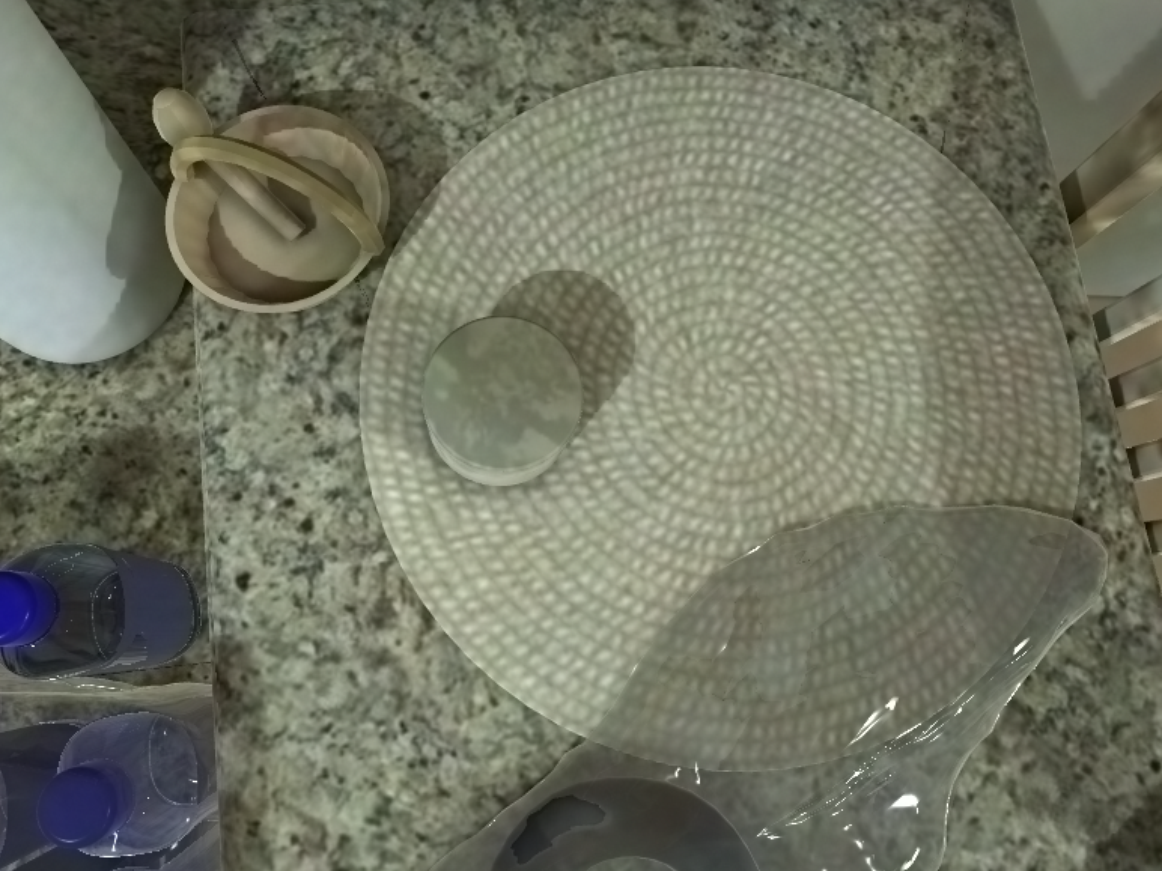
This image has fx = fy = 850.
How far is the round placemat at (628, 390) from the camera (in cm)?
45.0
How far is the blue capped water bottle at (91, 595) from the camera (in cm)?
40.5
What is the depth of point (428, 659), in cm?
40.2
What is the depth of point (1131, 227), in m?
1.04
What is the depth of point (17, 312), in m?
0.45
